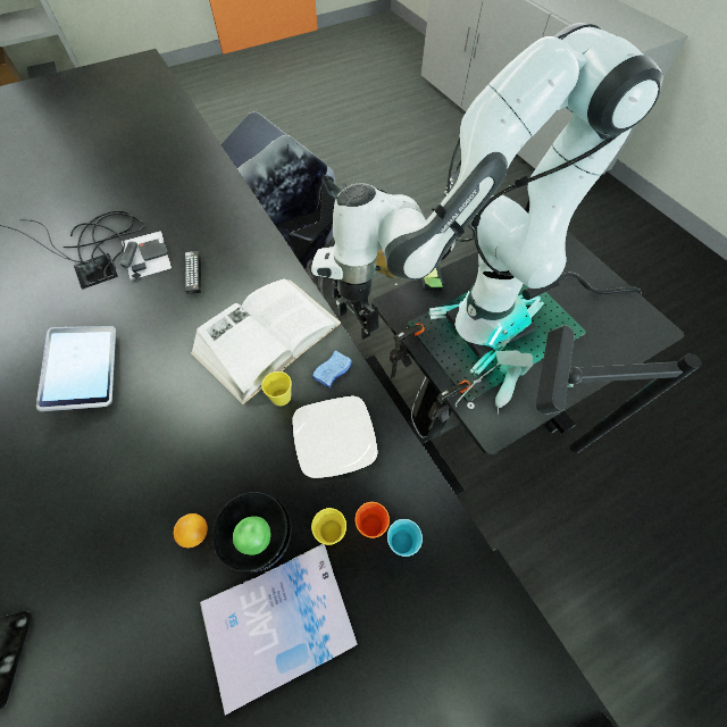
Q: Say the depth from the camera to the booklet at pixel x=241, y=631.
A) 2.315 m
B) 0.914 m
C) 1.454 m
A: B)
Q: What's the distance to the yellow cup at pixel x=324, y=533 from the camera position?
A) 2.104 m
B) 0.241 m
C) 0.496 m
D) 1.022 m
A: D)
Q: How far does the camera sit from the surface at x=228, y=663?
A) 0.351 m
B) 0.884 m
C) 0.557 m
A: B)
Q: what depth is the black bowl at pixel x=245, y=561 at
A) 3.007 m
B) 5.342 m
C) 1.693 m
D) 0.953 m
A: D)
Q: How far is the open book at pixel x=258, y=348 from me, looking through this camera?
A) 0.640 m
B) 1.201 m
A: B)
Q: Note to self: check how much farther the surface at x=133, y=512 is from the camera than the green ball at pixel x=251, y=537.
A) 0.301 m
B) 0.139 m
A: B)
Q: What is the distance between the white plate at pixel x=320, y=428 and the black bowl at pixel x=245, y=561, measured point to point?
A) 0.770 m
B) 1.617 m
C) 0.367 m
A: C)
